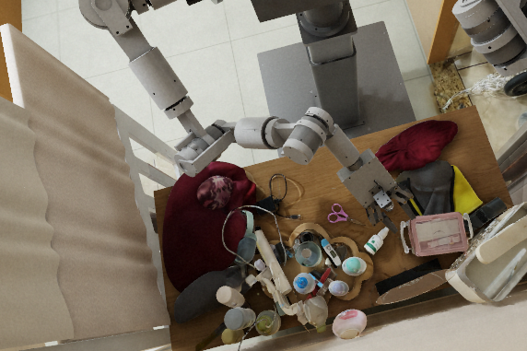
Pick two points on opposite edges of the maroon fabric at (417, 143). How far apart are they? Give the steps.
Physical span: about 11.1 cm
Opposite edges: (408, 127), (429, 162)
Apparent span = sqrt((429 - 408)^2 + (162 - 127)^2) = 41 px
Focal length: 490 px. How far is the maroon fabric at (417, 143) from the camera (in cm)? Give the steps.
Distance from the camera = focal length * physical span / apparent span = 490 * 11.1 / 41 = 132.7 cm
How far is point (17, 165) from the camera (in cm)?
88.2
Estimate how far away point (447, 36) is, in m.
2.232
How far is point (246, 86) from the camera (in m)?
2.542
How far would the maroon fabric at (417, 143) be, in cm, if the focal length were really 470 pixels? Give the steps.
Distance from the camera = focal length * physical span / apparent span = 470 * 11.1 / 41 = 127.2 cm
